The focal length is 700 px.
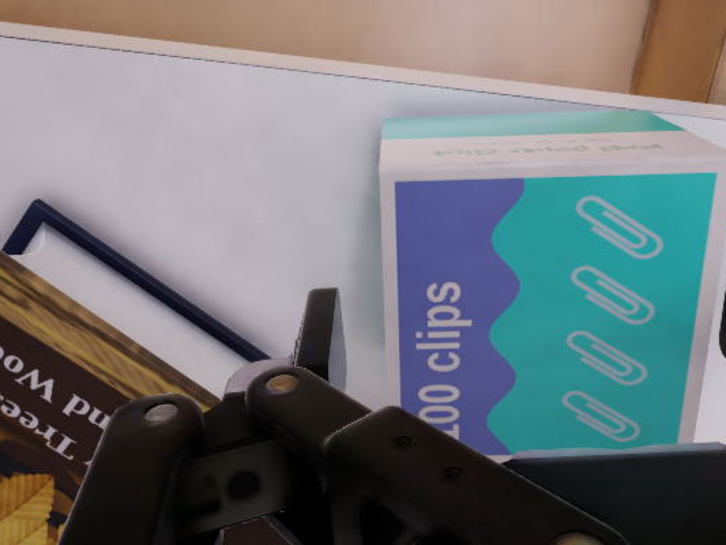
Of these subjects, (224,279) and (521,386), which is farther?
(224,279)

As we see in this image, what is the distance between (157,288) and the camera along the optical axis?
0.21 metres

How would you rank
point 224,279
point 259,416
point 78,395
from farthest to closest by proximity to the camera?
1. point 224,279
2. point 78,395
3. point 259,416

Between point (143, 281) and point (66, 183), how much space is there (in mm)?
35

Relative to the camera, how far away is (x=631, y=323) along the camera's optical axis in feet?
0.49

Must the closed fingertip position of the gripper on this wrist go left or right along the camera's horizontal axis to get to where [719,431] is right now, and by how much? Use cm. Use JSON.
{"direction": "right", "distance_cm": 7.7}

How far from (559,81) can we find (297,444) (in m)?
0.28

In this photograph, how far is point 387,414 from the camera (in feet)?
0.32

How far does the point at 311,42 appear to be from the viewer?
13.27 inches

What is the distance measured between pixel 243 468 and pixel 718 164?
4.15 inches

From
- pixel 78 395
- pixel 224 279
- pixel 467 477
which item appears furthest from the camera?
pixel 224 279

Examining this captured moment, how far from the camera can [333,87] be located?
0.19m

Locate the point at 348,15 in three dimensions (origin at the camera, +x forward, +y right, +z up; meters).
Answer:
(0.332, -0.007, 0.121)

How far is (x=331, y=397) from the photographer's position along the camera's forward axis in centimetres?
10.8

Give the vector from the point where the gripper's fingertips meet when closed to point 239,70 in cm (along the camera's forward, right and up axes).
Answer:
(1.9, -7.2, 5.8)

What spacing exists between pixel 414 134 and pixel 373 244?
47 millimetres

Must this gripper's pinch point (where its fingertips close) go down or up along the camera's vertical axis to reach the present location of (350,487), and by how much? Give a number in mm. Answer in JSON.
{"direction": "down", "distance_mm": 24}

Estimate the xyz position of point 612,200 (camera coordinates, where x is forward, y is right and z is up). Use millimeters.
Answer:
(139, 50, 14)

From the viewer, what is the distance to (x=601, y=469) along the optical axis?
0.304 ft

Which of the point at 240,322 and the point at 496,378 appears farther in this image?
the point at 240,322

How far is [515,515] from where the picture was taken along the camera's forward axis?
0.250 ft

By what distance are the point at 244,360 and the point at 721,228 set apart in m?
0.14

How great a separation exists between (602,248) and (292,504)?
0.08m

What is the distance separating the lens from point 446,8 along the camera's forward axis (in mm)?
329

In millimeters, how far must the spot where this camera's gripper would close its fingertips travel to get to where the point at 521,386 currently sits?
25

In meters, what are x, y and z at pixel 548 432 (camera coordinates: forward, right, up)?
(0.160, 0.042, -0.037)
